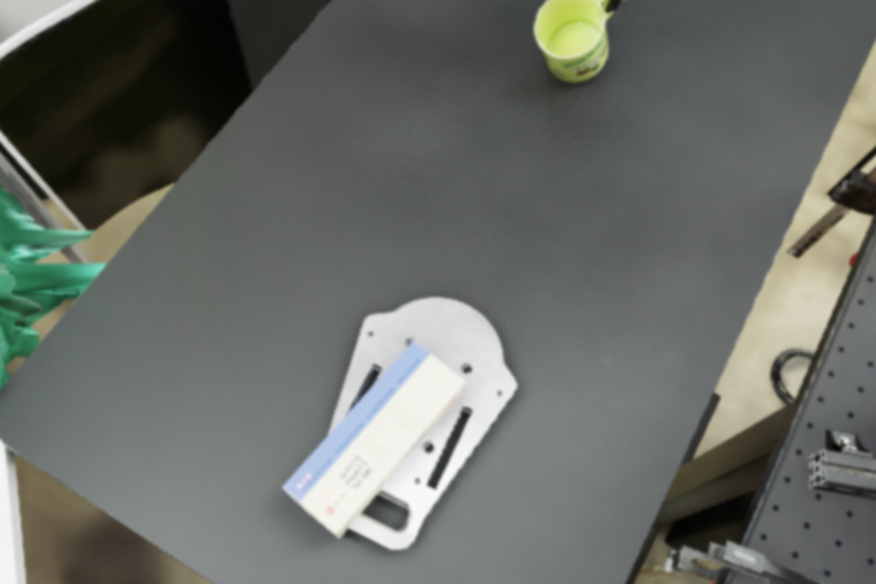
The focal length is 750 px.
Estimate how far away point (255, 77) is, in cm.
152.7
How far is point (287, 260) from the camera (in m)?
0.911
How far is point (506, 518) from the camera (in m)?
0.803
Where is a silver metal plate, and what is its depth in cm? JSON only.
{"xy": [461, 326], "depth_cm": 86.1}
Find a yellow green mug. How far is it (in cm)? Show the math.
Location: (565, 31)
Endpoints: (533, 24), (606, 33)
Apparent size = √((606 - 533)² + (33 - 24)²) = 74 px
Actual size ≈ 9.1 cm
Depth = focal length · actual size / apparent size = 750 · 9.1 / 74 = 92.2 cm
